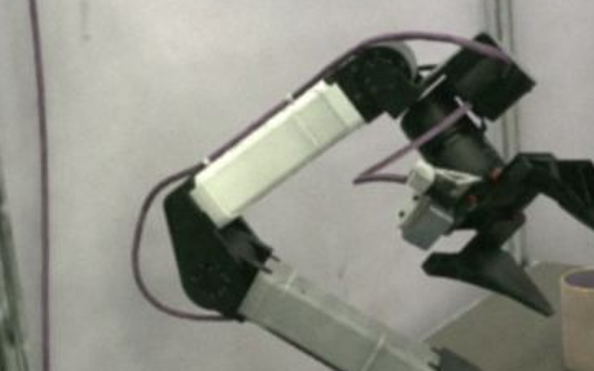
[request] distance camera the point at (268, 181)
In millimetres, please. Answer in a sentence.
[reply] Measured from the camera, the point at (268, 181) is 1026 mm away.
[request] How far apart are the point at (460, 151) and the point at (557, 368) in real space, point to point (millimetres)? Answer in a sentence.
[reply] Measured point to point, the point at (460, 151) and the point at (557, 368) are 547 mm apart.
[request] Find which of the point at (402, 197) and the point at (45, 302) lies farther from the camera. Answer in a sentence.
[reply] Of the point at (402, 197) and the point at (45, 302), the camera is farther from the point at (402, 197).
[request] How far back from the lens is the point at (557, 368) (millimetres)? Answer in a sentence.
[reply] By my estimate, the point at (557, 368) is 1407 mm from the camera.
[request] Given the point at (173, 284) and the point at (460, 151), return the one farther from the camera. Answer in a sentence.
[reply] In this photo, of the point at (173, 284) and the point at (460, 151), the more distant one is the point at (173, 284).
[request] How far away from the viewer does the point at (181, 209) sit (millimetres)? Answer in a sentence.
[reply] Looking through the camera, the point at (181, 209) is about 1027 mm away.
